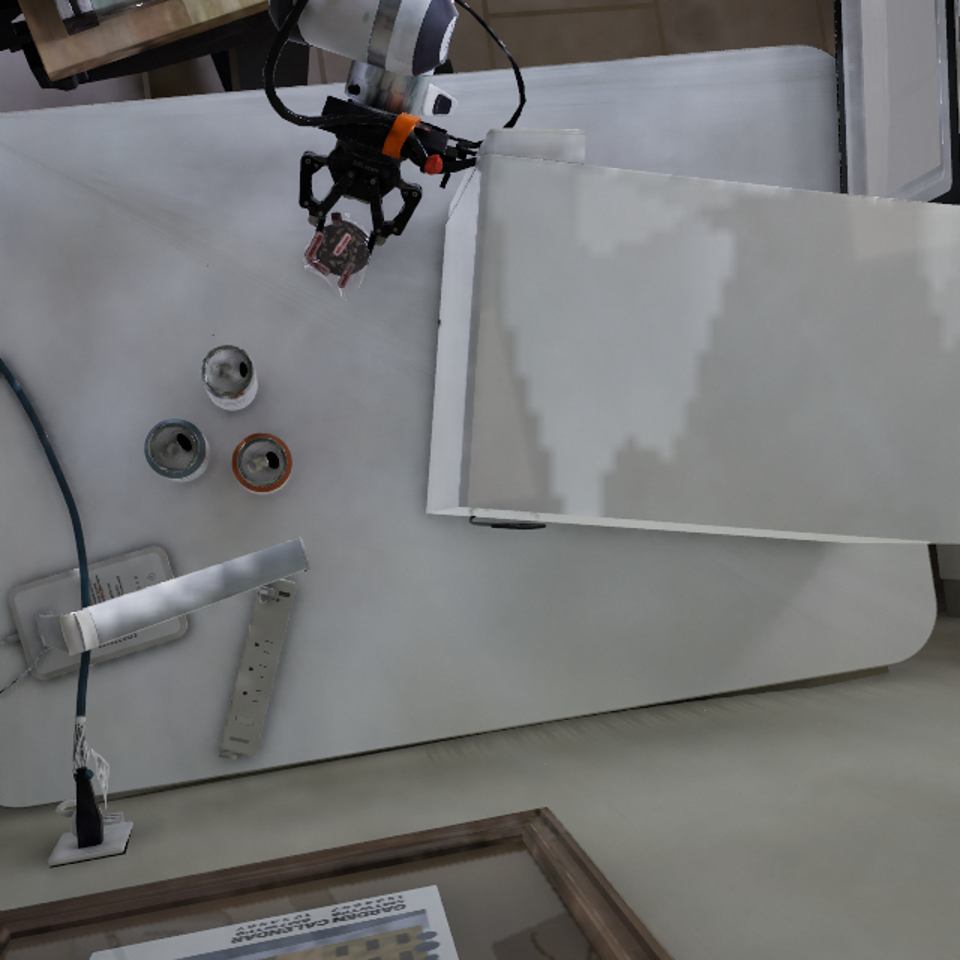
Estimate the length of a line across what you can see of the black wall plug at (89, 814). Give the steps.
Real span ≈ 6.4 cm
Endpoints: (89, 780), (89, 847)
Apparent span = 847 - 780 = 67 px
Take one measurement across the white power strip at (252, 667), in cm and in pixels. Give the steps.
Real span ≈ 4.2 cm
Endpoints: (240, 665), (275, 673)
Apparent span = √((275 - 240)² + (673 - 665)²) = 36 px
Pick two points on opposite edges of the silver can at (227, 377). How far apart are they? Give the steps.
Real span ≈ 5.9 cm
Endpoints: (205, 389), (254, 365)
Apparent span = √((254 - 205)² + (389 - 365)²) = 55 px
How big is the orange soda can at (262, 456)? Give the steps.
Real span ≈ 6.9 cm
Endpoints: (262, 432), (262, 494)
Apparent span = 494 - 432 = 62 px
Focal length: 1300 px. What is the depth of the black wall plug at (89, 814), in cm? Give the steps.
Distance from the camera = focal length × real span / apparent span = 1300 × 6.4 / 67 = 124.2 cm
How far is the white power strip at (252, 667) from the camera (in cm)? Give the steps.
Distance from the camera = focal length × real span / apparent span = 1300 × 4.2 / 36 = 151.7 cm
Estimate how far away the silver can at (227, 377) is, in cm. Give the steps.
Distance from the camera = focal length × real span / apparent span = 1300 × 5.9 / 55 = 139.5 cm
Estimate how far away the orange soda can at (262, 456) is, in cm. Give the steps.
Distance from the camera = focal length × real span / apparent span = 1300 × 6.9 / 62 = 144.7 cm
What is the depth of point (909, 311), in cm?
133.3
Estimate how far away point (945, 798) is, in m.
1.038
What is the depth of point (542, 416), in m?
1.270
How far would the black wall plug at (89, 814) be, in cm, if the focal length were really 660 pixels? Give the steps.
Distance from the camera = focal length × real span / apparent span = 660 × 6.4 / 67 = 63.0 cm
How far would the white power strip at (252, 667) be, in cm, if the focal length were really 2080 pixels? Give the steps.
Distance from the camera = focal length × real span / apparent span = 2080 × 4.2 / 36 = 242.7 cm
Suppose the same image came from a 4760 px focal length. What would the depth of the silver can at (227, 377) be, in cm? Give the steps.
Distance from the camera = focal length × real span / apparent span = 4760 × 5.9 / 55 = 510.6 cm
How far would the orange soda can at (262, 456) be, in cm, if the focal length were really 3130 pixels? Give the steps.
Distance from the camera = focal length × real span / apparent span = 3130 × 6.9 / 62 = 348.3 cm
